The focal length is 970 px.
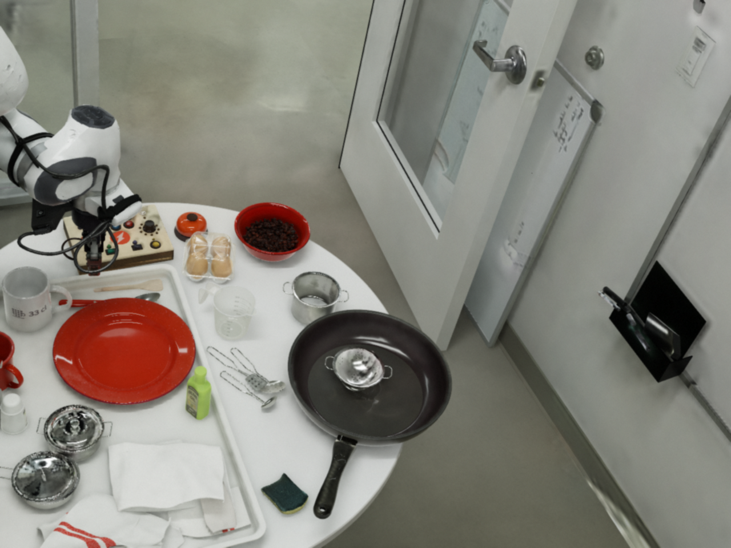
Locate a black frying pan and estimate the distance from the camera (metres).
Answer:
(417,385), 1.899 metres

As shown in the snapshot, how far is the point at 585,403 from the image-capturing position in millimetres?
2703

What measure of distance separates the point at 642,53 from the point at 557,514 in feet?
4.03

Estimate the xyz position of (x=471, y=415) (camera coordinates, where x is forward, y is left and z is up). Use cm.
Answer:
(282.0, -30.8, -41.2)

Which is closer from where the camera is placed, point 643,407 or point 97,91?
point 643,407

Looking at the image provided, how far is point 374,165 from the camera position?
320.7 centimetres

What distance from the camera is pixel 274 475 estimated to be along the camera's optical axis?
1701 millimetres

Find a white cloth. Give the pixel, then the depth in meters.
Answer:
[175, 464], 1.630 meters

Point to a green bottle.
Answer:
(200,399)

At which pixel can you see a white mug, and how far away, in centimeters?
(24, 314), 178.1 centimeters

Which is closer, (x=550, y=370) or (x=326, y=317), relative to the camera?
(x=326, y=317)

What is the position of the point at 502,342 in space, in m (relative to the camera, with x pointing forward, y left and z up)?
(3.025, -0.426, -0.214)

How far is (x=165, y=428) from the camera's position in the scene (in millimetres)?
1723

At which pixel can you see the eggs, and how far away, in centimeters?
(216,247), 197.5 centimeters

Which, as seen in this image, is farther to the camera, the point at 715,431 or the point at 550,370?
the point at 550,370

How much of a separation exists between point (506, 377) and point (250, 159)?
4.000ft

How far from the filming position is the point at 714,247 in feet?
7.01

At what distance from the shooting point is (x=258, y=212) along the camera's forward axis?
212.0 centimetres

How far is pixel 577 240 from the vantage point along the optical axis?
2.61 metres

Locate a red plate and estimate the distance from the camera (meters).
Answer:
(151, 352), 1.833 meters

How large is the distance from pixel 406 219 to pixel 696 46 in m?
1.14

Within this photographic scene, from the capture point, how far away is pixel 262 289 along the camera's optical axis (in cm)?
201.2

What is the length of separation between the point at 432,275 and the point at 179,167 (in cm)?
103.6
